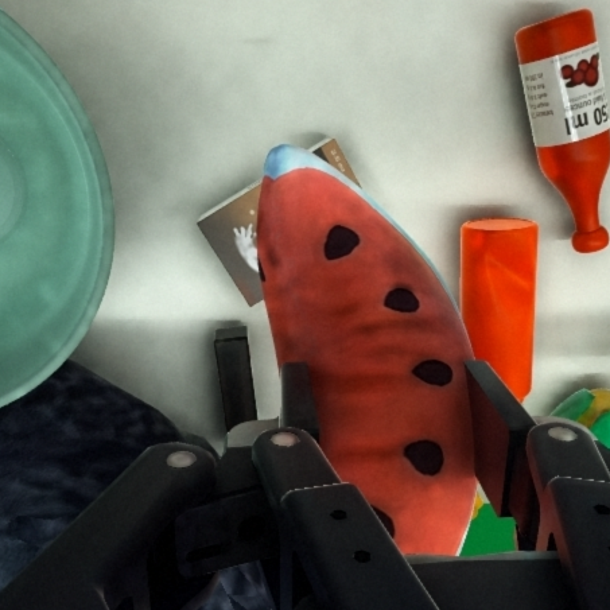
Camera-to-red toy ketchup bottle at pixel <568, 128> range (mm)? Answer: 302 millimetres
Can you measure the red toy ketchup bottle at pixel <568, 128> to the small black bar at pixel <241, 387> (mm)? Answer: 195 millimetres
Find the distance between the spot at <2, 244> and the spot at <418, 274>. (in mm) Answer: 222 millimetres
What's the camera depth reading for the spot at <466, 383> (mm)? Answer: 161 millimetres
In this image, is the spot at <418, 274> over 300 millimetres away from the camera? Write 1 for yes and 0 for no. Answer: 0
So how far away from us is the spot at <267, 68> in this picture (mm)? Answer: 313 millimetres
Depth of the small black bar at pixel <241, 387> from the viewer (mm)? Answer: 336 millimetres
